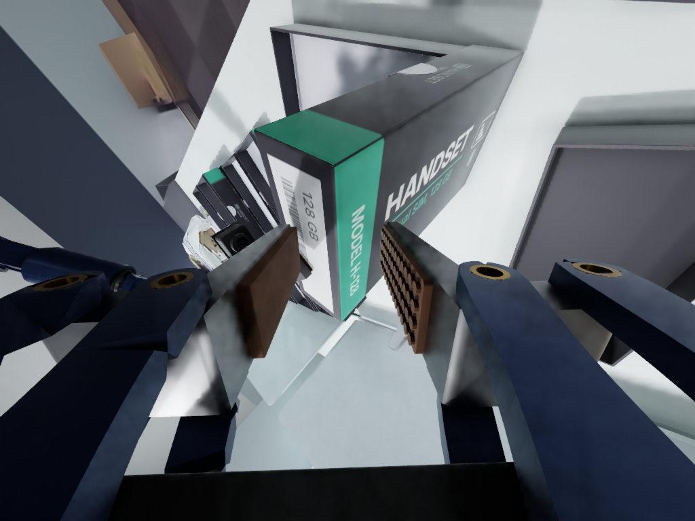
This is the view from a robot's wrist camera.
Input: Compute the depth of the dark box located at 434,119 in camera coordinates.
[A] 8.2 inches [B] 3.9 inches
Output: B
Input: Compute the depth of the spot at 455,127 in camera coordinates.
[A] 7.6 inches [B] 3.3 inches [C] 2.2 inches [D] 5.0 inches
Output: D
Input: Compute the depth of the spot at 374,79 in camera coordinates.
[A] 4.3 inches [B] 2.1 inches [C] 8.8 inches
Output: C
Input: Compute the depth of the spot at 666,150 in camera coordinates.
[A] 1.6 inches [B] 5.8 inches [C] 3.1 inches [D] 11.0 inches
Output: B
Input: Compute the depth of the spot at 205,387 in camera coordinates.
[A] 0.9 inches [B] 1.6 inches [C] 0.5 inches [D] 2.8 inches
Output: B
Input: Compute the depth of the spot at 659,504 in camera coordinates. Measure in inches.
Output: 0.5 inches
